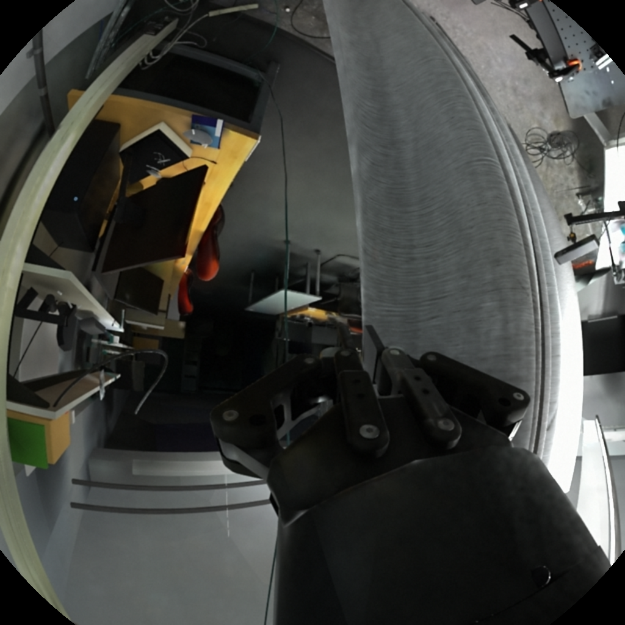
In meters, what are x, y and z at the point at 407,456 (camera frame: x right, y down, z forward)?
(0.028, 0.043, 0.069)

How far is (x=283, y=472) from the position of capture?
0.213 feet

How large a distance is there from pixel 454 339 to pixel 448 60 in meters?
0.359

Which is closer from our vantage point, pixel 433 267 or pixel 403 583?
pixel 403 583

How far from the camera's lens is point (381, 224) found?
0.231m

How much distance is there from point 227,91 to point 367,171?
1.347m

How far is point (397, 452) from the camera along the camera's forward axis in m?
0.071

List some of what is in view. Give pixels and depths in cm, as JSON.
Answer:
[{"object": "screen", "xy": [165, 209], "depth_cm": 83.4}, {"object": "flat blue box", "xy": [205, 129], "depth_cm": 87.7}]

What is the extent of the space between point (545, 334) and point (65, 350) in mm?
1601

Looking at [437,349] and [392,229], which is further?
[392,229]

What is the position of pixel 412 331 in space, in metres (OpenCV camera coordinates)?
(0.085, 0.016, 0.220)

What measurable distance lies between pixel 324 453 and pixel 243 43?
6.101 ft

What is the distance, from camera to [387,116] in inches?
10.20

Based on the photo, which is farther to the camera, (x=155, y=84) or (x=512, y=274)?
(x=155, y=84)

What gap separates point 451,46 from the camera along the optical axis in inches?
22.37

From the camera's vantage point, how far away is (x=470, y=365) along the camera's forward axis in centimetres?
17.3

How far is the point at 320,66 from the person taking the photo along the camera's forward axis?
1.150m

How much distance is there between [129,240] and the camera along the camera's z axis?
86.9 centimetres
